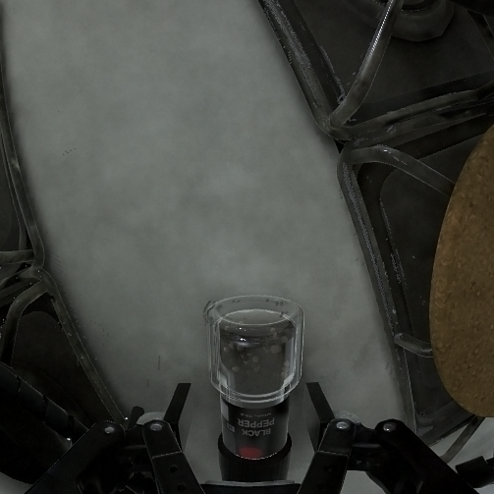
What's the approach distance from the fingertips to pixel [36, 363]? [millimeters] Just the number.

31

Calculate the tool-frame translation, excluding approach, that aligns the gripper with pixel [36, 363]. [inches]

left 6.2, then down 0.5

